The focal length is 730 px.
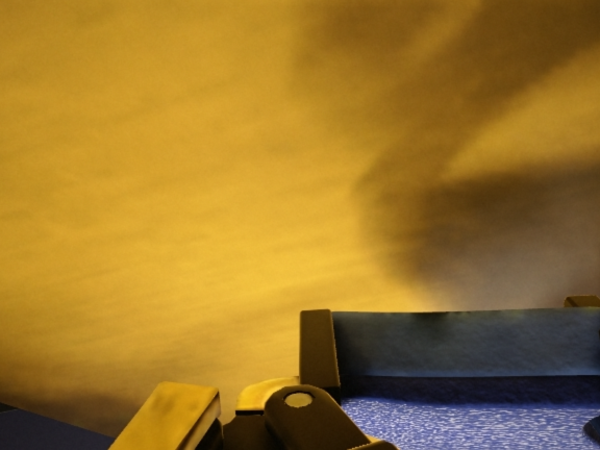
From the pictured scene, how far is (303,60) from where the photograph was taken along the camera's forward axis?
5.12 inches

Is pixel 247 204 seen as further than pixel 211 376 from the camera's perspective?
No

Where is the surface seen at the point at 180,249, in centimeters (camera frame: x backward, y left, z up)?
(-19.0, 3.1, -0.6)

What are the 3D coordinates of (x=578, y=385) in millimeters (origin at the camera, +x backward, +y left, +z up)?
(-141, -54, -31)

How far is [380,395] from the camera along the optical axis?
0.492ft

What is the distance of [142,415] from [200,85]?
6.0cm

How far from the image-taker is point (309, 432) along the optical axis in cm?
11.0

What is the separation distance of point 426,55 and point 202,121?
0.148 ft

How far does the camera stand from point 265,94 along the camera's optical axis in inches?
5.41

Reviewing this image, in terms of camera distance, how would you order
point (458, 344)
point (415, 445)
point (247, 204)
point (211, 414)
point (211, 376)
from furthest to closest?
point (211, 376) > point (415, 445) > point (247, 204) > point (458, 344) > point (211, 414)

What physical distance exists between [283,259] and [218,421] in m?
0.088

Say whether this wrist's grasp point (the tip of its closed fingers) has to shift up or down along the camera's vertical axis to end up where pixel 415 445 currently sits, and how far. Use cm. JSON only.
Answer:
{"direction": "down", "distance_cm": 3.6}

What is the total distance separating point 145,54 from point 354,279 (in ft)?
0.357

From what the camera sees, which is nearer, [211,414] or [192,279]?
[211,414]

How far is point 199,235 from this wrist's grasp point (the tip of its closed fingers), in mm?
66

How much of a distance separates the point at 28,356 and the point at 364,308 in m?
0.118

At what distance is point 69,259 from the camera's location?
19.1cm

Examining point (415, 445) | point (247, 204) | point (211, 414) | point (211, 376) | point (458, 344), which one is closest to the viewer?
point (211, 414)

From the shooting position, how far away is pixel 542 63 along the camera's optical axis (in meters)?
0.135

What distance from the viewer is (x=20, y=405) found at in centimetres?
30.4

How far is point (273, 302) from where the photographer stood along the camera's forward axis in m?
0.226

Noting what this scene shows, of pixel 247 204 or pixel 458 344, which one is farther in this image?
pixel 247 204

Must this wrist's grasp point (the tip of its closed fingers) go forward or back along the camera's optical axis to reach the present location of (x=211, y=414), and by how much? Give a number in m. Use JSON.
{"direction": "back", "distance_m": 0.055}

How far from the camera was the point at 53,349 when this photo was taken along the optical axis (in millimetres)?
248

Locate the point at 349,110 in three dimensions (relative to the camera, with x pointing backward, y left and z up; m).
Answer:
(-0.144, -0.010, 0.023)

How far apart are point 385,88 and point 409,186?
38 millimetres

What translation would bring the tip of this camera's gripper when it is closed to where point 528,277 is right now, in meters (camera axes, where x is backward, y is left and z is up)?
(-0.052, -0.036, 0.010)
